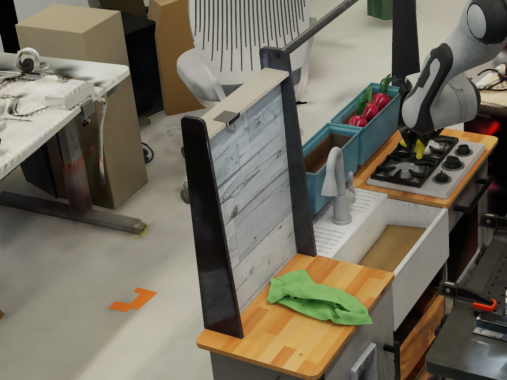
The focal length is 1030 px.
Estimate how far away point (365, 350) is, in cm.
226.6
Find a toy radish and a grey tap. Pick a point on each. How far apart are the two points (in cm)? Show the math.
Toy radish: pixel (361, 107), depth ≈ 270.1 cm
Grey tap: pixel (333, 161), depth ≈ 238.7 cm
Difference in the image plane ≈ 17.9 cm
Depth difference = 270.1 - 238.7 = 31.4 cm
Straight-line distance = sqrt(difference in the image plane^2 + depth difference^2) = sqrt(17.9^2 + 31.4^2) = 36.1 cm
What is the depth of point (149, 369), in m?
3.017
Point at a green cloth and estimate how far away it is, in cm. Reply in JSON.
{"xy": [302, 286], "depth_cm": 223.6}
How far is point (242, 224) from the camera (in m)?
2.198
